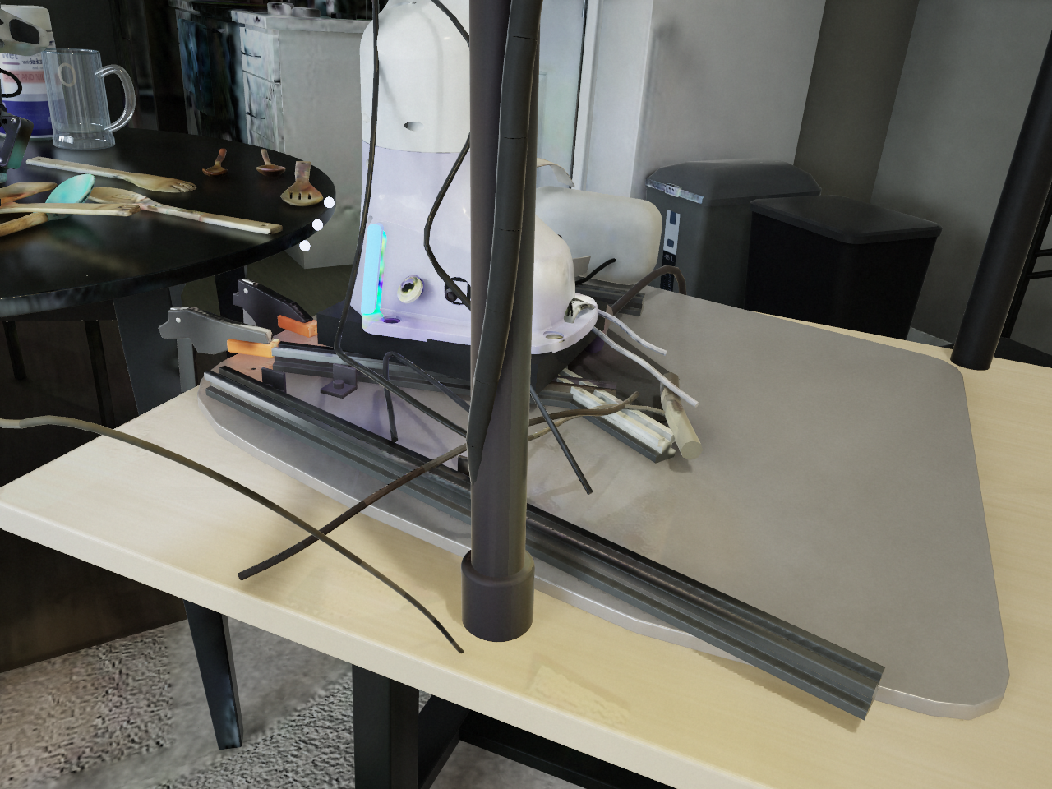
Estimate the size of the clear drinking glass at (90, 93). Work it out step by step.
Real span ≈ 16.9 cm
Edges: (84, 49), (98, 148)
Apparent span = √((98 - 84)² + (148 - 49)²) = 100 px
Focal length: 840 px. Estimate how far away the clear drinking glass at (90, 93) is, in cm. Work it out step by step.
Distance from the camera = focal length · real span / apparent span = 840 · 16.9 / 100 = 142.0 cm
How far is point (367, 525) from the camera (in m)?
0.54
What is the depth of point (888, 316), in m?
2.10
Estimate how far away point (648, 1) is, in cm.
218.6
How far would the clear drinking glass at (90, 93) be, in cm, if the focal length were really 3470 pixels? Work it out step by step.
Distance from the camera = focal length · real span / apparent span = 3470 · 16.9 / 100 = 586.4 cm
